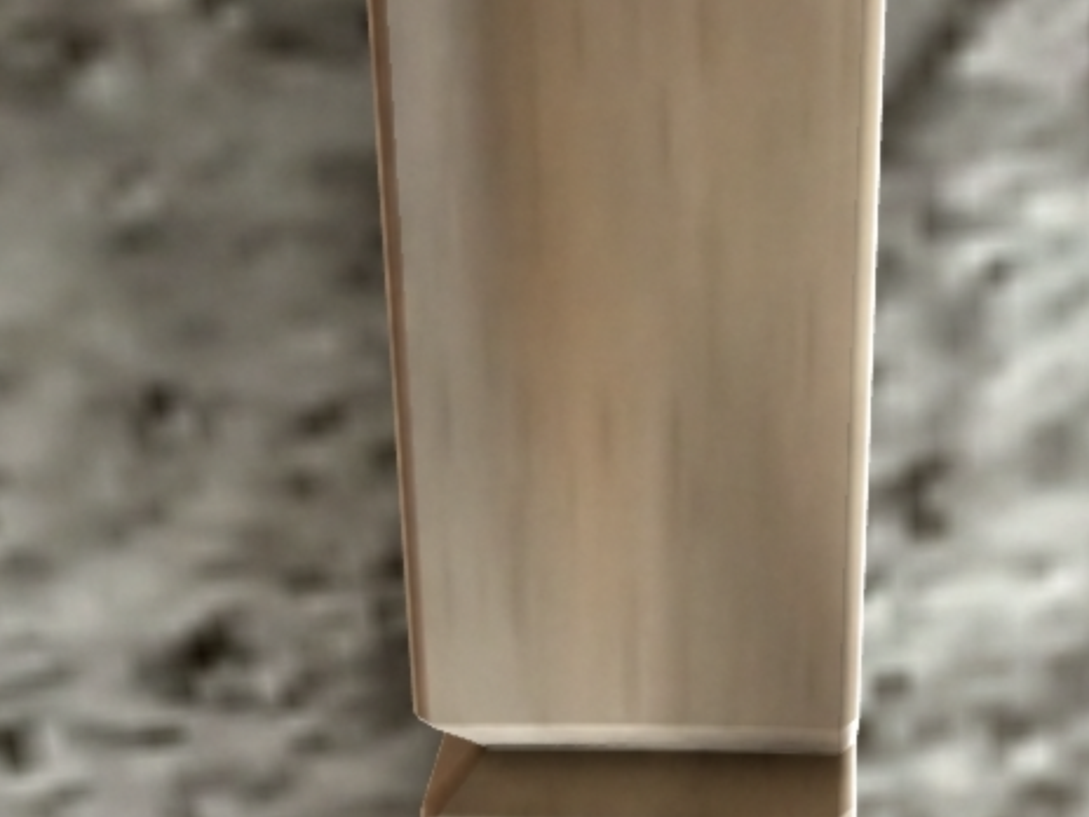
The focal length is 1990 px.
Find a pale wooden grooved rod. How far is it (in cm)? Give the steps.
Location: (583, 193)
Endpoints: (404, 558), (865, 558)
Size in pixels = 865 - 404 = 461 px
Physical size: about 2.5 cm
Depth = focal length * physical size / size in pixels = 1990 * 2.5 / 461 = 10.8 cm
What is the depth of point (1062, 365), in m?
0.169
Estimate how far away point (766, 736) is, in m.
0.113
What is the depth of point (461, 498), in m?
0.106
